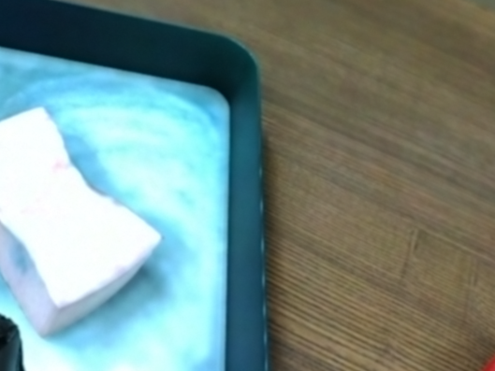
Prompt: camera to the spot at pixel (343, 367) distance pls
Report lengths in cm. Digits only.
Response: 25.7

Prompt: how to center the jaws on the spot at pixel (343, 367)? left or right, up or down, how much
Report lengths in cm. Digits only. Positive means left and up.
Response: [-4.4, -12.3]

Prompt: I want to know the distance between the gripper fingertips and the spot at pixel (369, 324). Report lengths in cm. Digits only.
Response: 19.3

